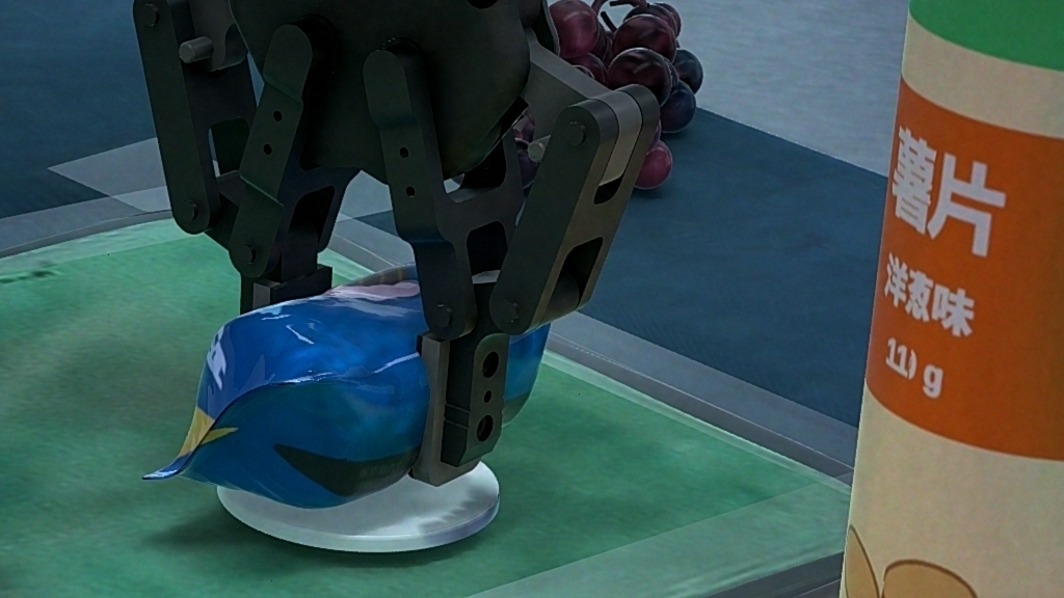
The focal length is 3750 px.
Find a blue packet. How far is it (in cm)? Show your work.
Location: (349, 372)
Edges: (259, 308), (322, 508)
Span in pixels = √((322 - 259)² + (508 - 308)²) = 210 px
Actual span ≈ 4.8 cm
Distance = focal length · actual span / span in pixels = 3750 · 4.8 / 210 = 85.7 cm
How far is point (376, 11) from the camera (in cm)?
84.7
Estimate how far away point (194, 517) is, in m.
0.888
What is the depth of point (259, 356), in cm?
85.1
